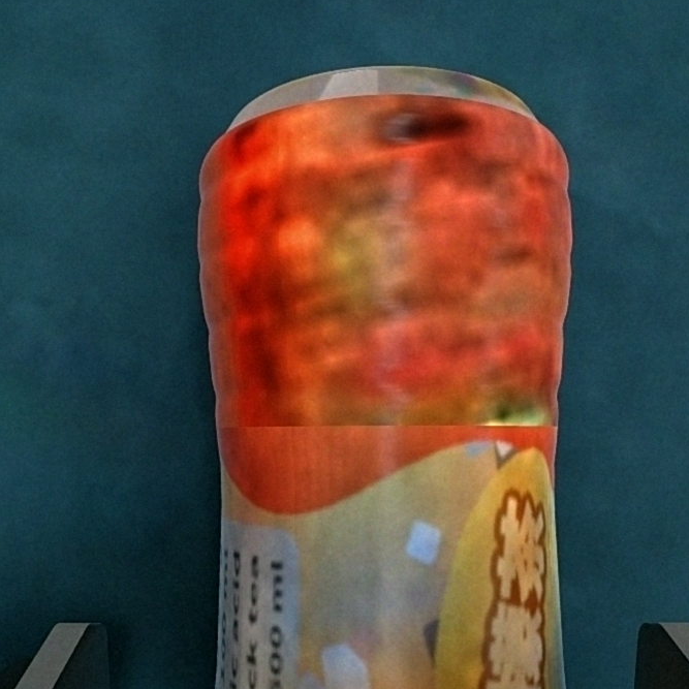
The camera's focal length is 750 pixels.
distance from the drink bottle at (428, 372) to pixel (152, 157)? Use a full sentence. The direct distance between the drink bottle at (428, 372) and pixel (152, 157) works out to 89 mm.
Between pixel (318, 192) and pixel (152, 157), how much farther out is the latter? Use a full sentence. Seen from the camera, pixel (152, 157) lies further off than pixel (318, 192) by about 55 mm.
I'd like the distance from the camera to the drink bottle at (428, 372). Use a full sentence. The z-distance from the camera to the drink bottle at (428, 372) is 104 mm.
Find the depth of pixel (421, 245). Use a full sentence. Pixel (421, 245) has a depth from the camera of 104 mm.
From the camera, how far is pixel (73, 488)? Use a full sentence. The estimated depth of pixel (73, 488) from the camera is 149 mm.
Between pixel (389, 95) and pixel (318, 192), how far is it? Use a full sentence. Taking depth into account, pixel (318, 192) and pixel (389, 95) are 17 mm apart.
